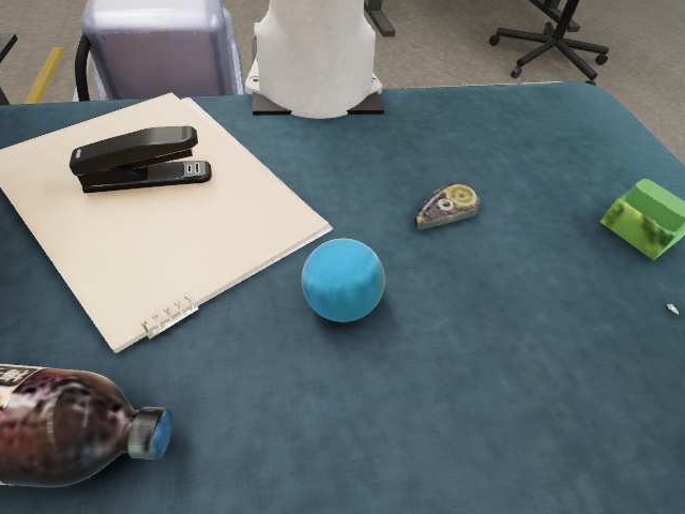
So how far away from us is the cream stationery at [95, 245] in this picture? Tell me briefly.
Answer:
The depth is 0.393 meters.
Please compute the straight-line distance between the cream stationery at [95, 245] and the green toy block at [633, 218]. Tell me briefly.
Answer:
Roughly 0.520 meters in a straight line.
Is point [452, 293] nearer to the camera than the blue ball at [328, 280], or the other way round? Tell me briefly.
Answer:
The blue ball at [328, 280] sits closer.
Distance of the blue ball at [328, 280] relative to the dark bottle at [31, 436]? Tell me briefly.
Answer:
My estimate is 0.194 meters.
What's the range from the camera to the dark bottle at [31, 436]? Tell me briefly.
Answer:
Around 0.237 meters.
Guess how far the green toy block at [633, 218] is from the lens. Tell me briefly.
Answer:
Around 0.436 meters.
